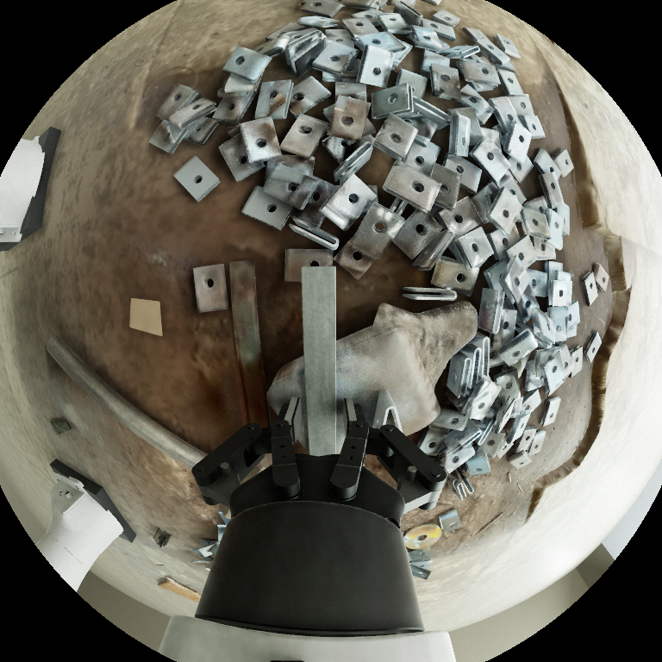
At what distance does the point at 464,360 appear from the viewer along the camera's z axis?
21.3 centimetres

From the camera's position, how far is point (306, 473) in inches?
4.45

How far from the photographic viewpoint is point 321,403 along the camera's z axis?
0.651 ft

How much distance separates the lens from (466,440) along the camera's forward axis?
0.23m

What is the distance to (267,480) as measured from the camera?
0.11m

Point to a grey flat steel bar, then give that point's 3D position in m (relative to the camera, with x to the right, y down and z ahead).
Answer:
[319,303], at (-0.008, -0.020, 0.180)

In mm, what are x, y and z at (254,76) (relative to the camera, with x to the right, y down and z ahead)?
(-65, -216, 128)

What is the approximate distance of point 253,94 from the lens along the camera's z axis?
0.16 metres

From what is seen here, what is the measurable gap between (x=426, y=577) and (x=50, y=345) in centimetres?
64.7

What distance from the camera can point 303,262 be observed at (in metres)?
0.21

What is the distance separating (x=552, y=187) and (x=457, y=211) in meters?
0.16

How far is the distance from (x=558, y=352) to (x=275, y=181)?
32.9 centimetres

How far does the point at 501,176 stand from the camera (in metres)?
0.18

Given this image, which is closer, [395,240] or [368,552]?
[368,552]

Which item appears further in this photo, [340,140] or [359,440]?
[340,140]

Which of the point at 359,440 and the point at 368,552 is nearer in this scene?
the point at 368,552

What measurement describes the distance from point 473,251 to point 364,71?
0.20 meters

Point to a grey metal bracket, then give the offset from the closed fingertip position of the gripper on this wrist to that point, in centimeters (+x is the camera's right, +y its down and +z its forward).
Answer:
(384,409), offset (4.7, -0.6, -1.7)

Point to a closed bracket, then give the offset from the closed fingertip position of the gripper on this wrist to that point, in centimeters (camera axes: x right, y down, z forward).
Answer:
(365, 234), offset (3.6, -14.3, -0.3)

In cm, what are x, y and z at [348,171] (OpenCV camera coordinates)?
(1.5, -13.1, 17.8)
